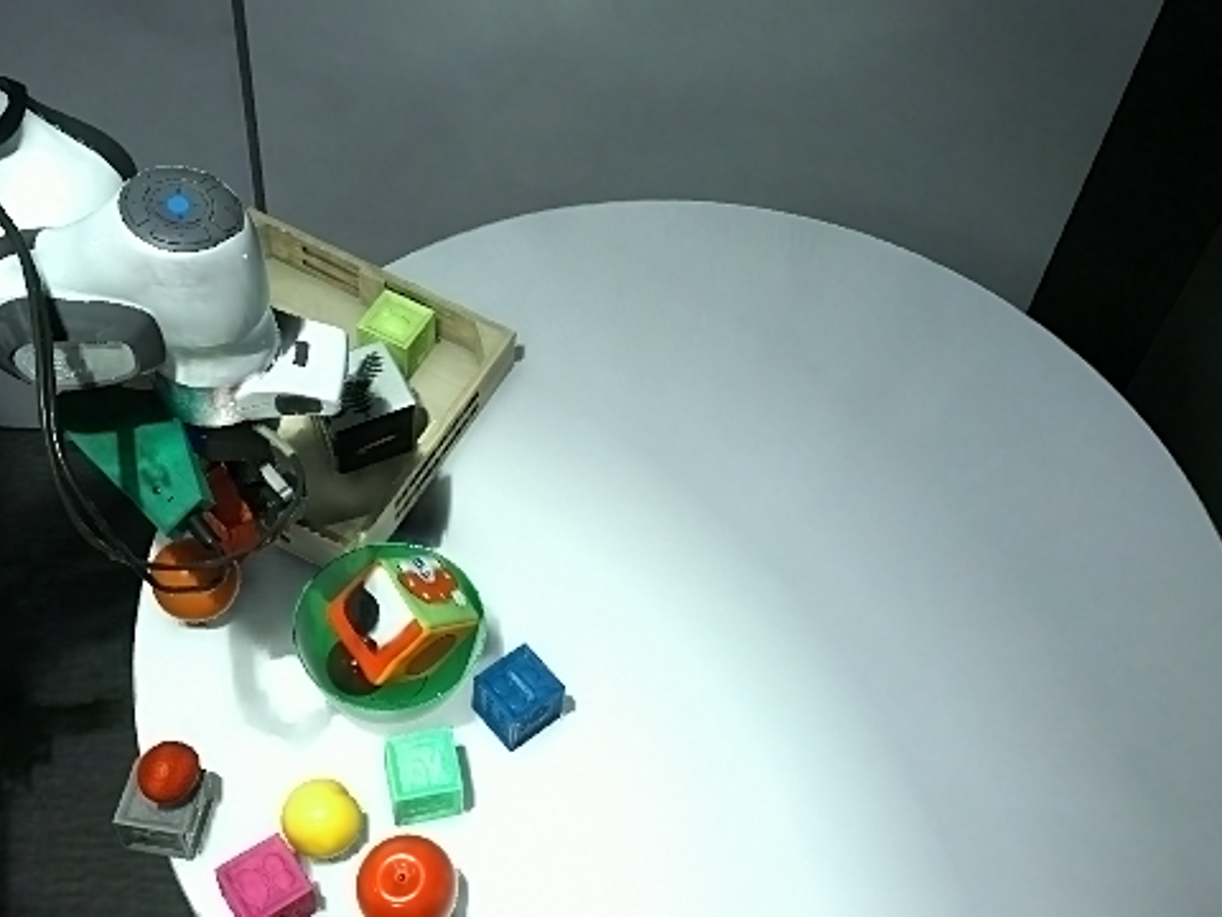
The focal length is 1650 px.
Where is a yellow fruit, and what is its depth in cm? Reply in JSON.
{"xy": [324, 821], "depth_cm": 124.9}
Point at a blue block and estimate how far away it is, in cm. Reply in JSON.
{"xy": [510, 706], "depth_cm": 132.6}
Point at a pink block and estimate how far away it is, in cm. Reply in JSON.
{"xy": [268, 885], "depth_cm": 121.7}
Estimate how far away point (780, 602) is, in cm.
148.0
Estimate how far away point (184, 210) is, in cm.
98.7
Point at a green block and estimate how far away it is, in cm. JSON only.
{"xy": [423, 757], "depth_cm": 129.0}
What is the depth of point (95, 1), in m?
1.72
